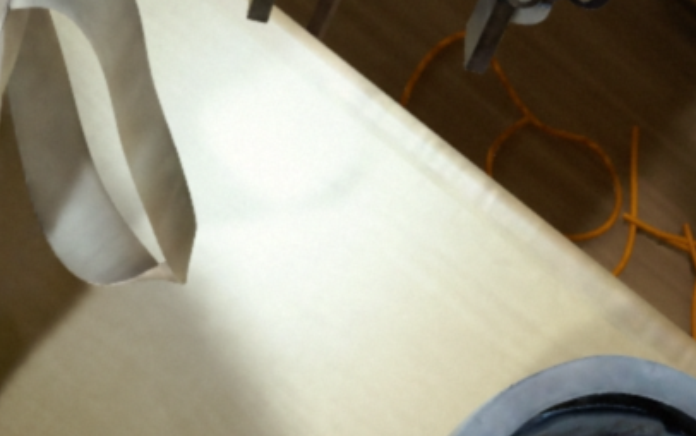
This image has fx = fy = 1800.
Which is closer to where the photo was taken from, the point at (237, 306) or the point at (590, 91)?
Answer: the point at (237, 306)
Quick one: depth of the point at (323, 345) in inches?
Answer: 36.7 inches
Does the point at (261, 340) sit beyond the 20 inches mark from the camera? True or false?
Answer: true
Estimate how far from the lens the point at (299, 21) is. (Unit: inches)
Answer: 73.6 inches
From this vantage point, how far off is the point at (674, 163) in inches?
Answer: 75.3 inches
